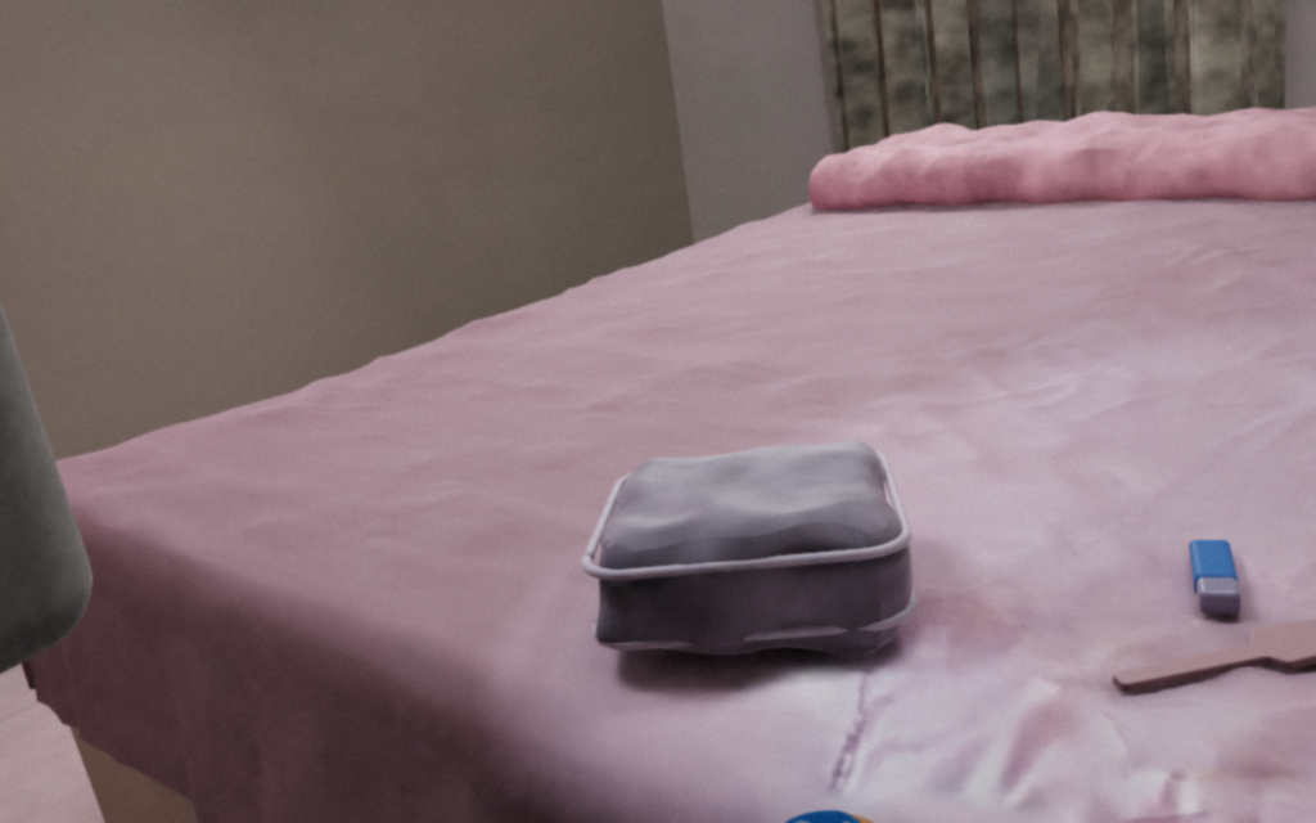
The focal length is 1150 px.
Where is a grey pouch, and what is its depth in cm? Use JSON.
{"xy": [826, 522], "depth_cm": 60.0}
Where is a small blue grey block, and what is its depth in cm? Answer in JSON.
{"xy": [1211, 585], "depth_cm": 61.5}
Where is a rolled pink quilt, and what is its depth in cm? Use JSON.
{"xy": [1270, 136], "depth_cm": 157.6}
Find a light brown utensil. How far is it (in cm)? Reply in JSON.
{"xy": [1263, 642], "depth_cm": 57.3}
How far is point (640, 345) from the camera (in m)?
1.410
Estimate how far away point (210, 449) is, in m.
1.225
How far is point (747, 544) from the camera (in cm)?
59.7
